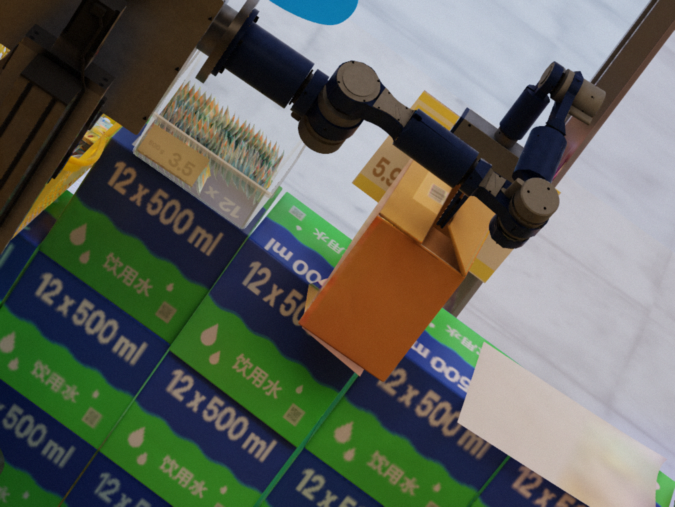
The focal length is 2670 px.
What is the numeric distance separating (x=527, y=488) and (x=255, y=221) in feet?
2.137

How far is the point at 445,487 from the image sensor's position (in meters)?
4.603

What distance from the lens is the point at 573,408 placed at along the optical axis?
469.9 cm

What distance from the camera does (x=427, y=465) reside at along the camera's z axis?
180.97 inches

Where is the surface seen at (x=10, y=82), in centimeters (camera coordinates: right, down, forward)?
(-47.4, -24.8, 386.9)

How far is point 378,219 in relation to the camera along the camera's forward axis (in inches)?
168.99

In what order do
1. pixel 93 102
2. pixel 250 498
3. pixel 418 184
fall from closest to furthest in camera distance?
1. pixel 93 102
2. pixel 418 184
3. pixel 250 498

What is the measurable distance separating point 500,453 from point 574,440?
0.496ft

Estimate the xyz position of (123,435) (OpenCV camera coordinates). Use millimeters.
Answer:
(-382, 324, 4766)

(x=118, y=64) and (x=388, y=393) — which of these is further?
(x=388, y=393)

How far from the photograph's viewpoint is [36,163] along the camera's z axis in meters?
3.917

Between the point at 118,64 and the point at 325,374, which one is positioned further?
the point at 325,374

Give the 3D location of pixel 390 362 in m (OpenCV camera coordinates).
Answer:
(0.087, 0.179, 4.398)

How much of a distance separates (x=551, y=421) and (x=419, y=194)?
19.78 inches

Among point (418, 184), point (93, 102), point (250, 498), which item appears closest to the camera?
point (93, 102)

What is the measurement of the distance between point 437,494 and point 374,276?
48.2cm

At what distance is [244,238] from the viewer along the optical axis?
4540 mm

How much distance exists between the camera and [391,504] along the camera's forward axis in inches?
182.94

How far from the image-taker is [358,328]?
4386mm

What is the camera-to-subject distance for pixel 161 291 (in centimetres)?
462.9

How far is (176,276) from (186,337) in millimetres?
110

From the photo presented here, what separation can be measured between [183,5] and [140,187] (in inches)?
28.47

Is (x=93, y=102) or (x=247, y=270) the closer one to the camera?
(x=93, y=102)
